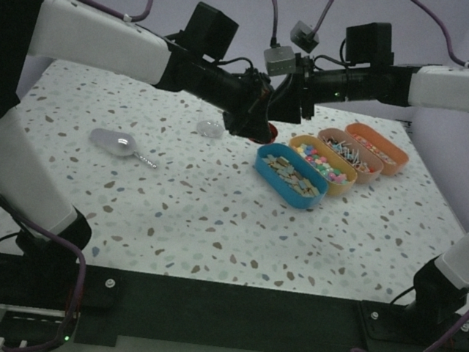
Operator: Longest side of the blue box at x=281, y=149 — how long? Tell me briefly.
Robot: close to 0.197 m
